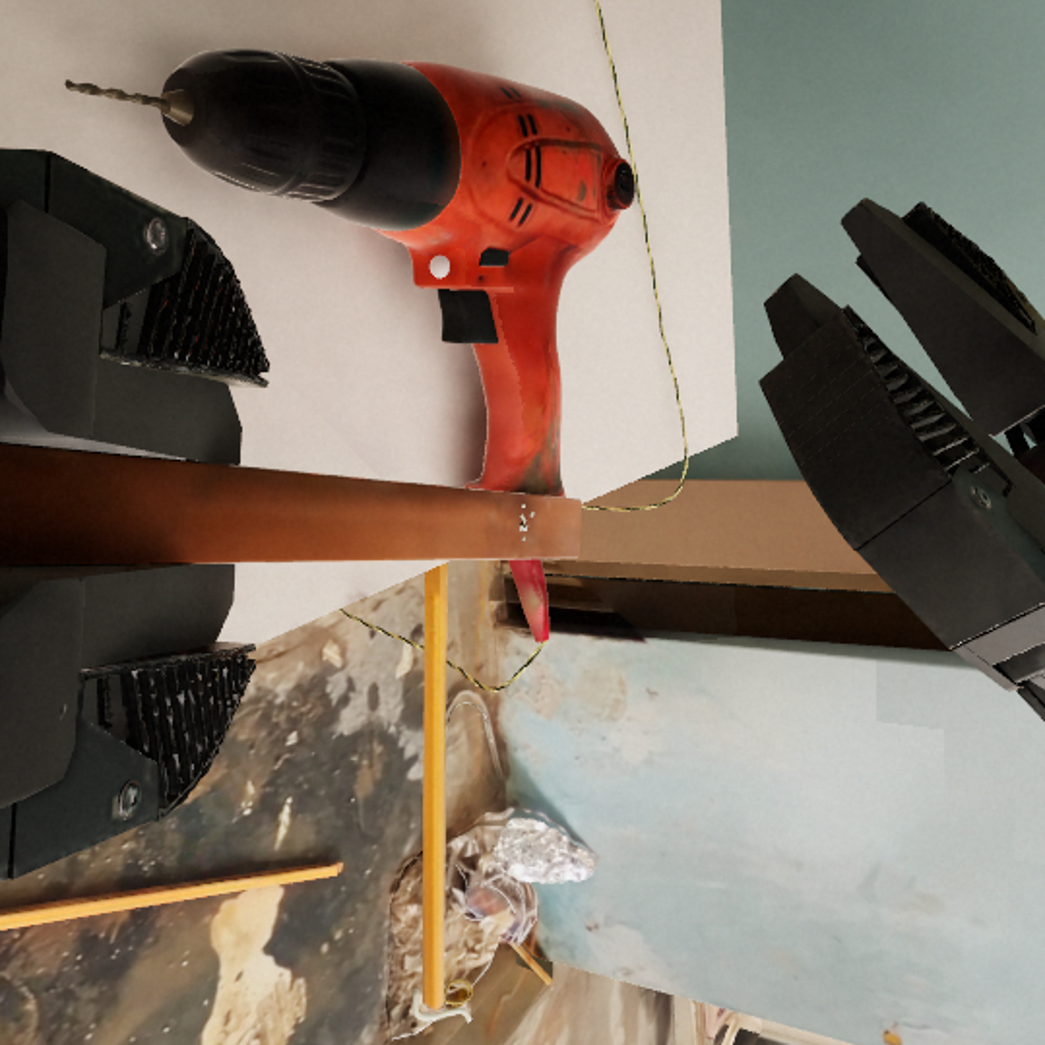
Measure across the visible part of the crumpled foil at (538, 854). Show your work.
Real size ≈ 14.8 cm
Edges: (498, 834), (585, 878)
Size in the image = √((585 - 498)² + (878 - 834)²) = 97 px
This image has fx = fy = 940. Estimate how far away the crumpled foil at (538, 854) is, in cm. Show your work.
Distance from the camera = focal length · real size / size in the image = 940 · 14.8 / 97 = 143.4 cm
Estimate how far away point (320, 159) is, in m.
0.293
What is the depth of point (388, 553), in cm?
21.3
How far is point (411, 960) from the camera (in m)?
1.285
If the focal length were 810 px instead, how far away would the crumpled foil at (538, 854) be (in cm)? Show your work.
Distance from the camera = focal length · real size / size in the image = 810 · 14.8 / 97 = 123.6 cm
